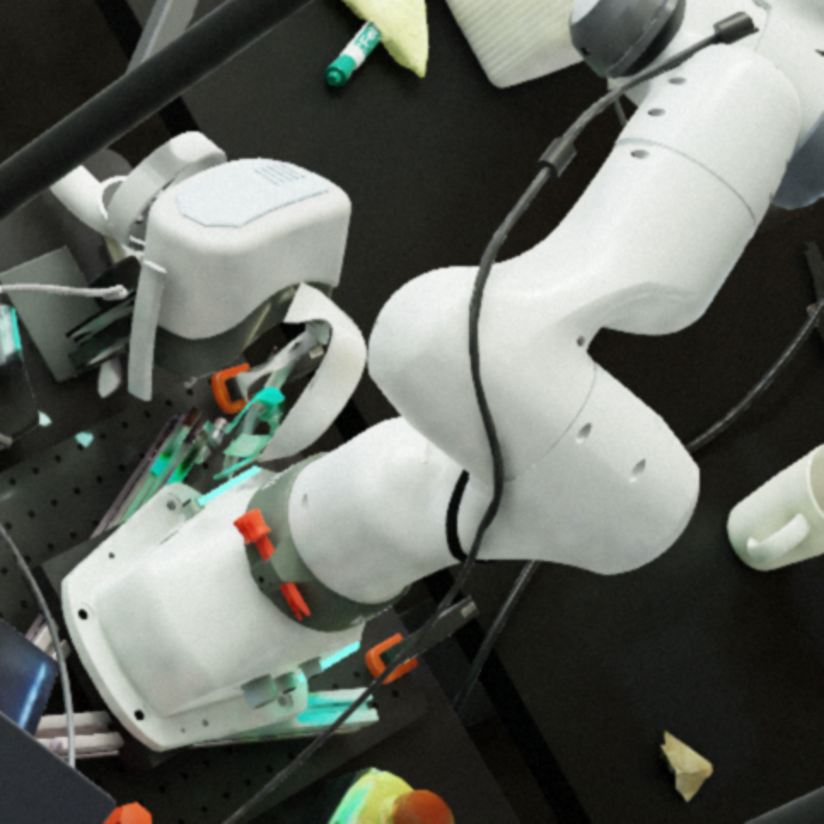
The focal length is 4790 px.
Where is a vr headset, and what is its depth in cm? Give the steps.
Position in the image: (260, 248)
Endpoints: (247, 158), (247, 464)
Size in the image = 464 - 158 = 306 px
Physical size ≈ 21.8 cm
Distance from the camera = focal length · physical size / size in the image = 4790 · 21.8 / 306 = 341.2 cm
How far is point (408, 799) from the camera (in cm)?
337.4
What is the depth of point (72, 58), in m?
4.734
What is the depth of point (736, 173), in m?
3.172
